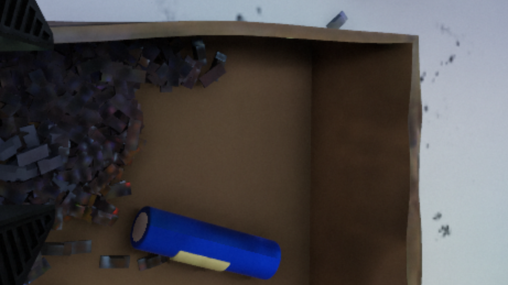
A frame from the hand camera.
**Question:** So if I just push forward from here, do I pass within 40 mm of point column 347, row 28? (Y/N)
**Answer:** N

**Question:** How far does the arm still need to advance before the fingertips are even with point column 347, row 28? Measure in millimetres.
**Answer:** 203

